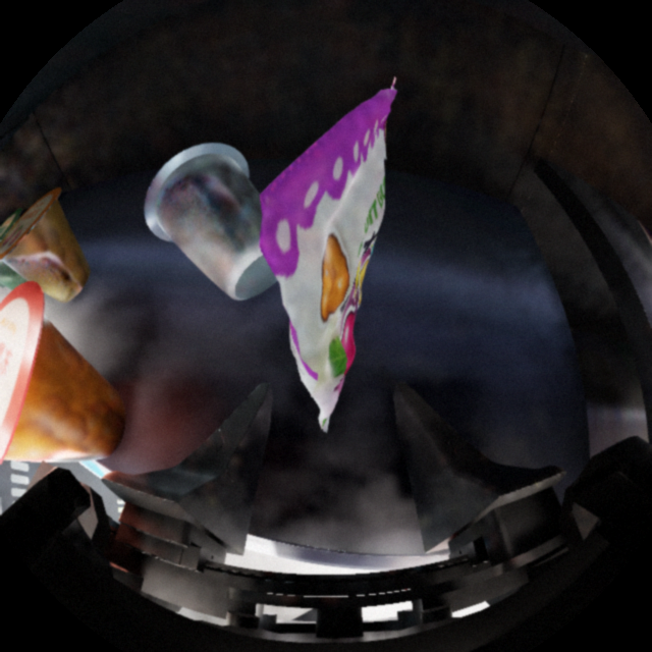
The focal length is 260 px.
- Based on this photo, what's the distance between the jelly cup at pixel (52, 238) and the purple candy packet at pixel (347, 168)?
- 24 centimetres
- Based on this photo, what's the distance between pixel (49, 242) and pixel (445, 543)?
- 30 centimetres
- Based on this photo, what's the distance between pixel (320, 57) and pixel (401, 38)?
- 8 centimetres
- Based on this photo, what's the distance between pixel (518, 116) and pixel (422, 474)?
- 33 centimetres
